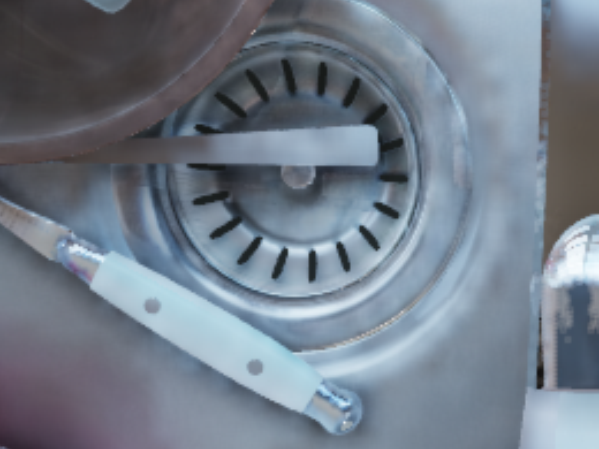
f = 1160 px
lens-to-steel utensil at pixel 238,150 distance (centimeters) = 37.4
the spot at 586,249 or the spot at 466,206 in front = spot at 586,249
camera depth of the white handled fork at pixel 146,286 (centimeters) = 35.4
